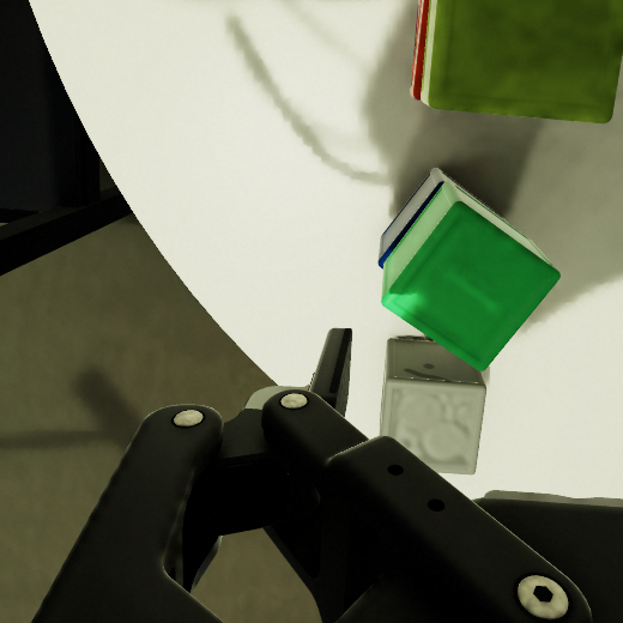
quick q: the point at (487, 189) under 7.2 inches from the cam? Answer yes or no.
No.

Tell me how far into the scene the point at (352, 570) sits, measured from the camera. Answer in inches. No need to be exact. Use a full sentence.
From the look of it, the point at (352, 570) is 4 inches from the camera.

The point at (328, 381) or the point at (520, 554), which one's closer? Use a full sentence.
The nearer to the camera, of the point at (520, 554) and the point at (328, 381), is the point at (520, 554).

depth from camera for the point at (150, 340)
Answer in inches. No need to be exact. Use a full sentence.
Looking through the camera, the point at (150, 340) is about 47 inches away.

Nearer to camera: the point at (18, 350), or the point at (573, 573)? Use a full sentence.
Comparing the point at (18, 350) and the point at (573, 573), the smaller distance from the camera belongs to the point at (573, 573).

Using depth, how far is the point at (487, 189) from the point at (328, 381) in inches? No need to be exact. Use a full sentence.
The real-world distance between the point at (487, 189) and the point at (328, 381) is approximately 9 inches.

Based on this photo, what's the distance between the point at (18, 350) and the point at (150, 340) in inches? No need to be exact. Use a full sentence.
Between the point at (18, 350) and the point at (150, 340), the distance is 10 inches.

